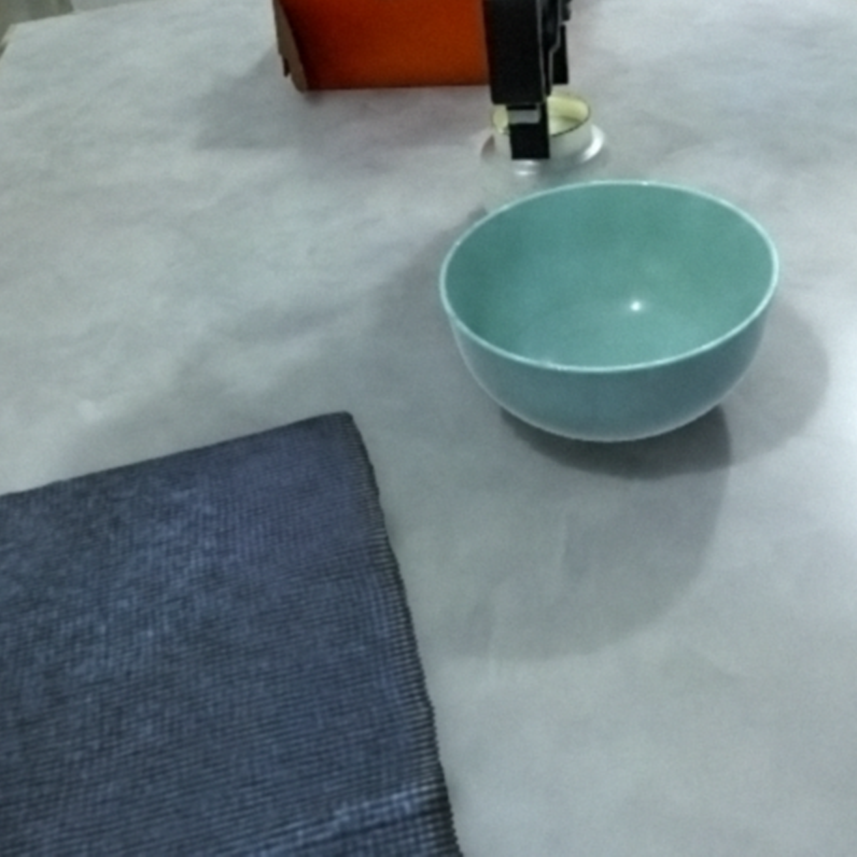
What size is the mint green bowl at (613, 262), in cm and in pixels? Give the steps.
Real size ~ 14.5 cm
Edges: (446, 310), (770, 310)
Apparent size = 770 - 446 = 324 px
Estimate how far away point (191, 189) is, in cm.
75.8
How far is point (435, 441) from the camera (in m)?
0.518
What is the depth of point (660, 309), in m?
0.552
